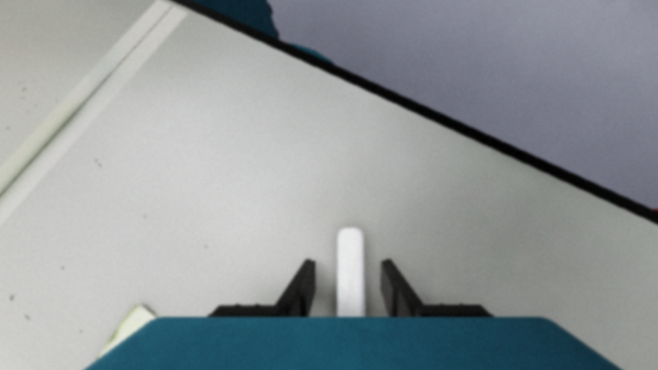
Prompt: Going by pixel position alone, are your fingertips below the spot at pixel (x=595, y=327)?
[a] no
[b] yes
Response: a

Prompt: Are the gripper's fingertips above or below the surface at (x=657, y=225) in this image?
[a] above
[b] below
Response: b

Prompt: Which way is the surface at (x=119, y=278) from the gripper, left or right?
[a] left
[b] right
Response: a

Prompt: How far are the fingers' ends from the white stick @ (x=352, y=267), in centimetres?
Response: 1.0 cm.

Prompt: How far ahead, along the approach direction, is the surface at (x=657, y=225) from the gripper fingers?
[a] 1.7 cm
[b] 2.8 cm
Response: b

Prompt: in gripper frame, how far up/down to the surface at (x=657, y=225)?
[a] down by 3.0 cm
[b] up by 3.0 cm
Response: b

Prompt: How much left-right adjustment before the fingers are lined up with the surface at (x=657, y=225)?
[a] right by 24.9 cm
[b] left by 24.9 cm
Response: a

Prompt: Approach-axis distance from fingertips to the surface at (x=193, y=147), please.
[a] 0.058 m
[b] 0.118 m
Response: a

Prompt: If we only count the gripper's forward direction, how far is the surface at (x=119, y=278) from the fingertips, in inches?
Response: 0.5 in.

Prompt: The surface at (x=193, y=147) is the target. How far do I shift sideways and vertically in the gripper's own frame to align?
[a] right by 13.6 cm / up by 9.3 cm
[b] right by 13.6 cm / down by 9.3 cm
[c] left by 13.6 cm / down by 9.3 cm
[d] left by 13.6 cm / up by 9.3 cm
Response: d

